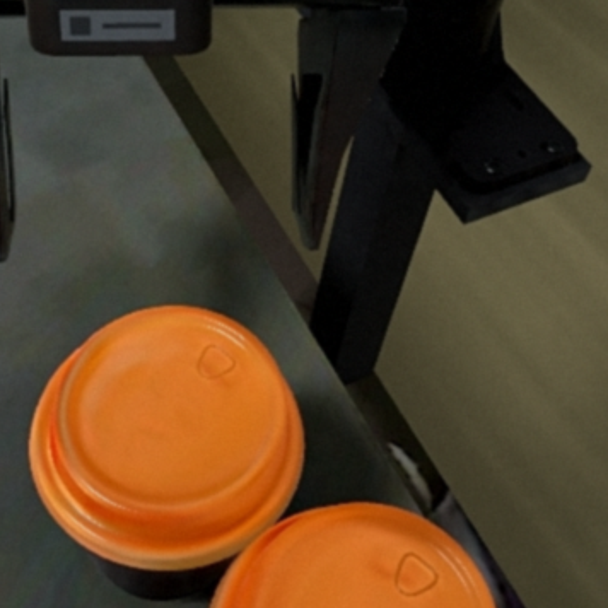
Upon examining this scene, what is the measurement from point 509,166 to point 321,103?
24.1cm

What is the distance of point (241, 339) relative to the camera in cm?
33.6

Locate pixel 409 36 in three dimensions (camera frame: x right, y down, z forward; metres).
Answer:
(0.055, -0.141, 0.533)

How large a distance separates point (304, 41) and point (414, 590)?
0.178 metres

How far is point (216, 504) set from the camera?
0.306m

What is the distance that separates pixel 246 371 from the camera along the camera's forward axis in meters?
0.331

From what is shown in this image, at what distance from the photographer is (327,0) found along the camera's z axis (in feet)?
0.944

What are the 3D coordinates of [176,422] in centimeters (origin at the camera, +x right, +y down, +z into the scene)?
(-4.0, 3.7, 32.0)

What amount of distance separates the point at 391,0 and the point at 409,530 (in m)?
0.155

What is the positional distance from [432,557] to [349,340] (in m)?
0.467

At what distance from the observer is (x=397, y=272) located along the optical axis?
2.360ft

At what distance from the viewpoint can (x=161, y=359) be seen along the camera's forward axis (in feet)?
1.086

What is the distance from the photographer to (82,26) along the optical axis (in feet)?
0.725

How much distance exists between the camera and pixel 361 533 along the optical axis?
305 mm

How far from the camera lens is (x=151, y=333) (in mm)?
336

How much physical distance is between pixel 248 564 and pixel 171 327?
0.263 feet

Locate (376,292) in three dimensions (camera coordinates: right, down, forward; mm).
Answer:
(51, -8, 729)

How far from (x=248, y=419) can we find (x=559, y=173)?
284 mm
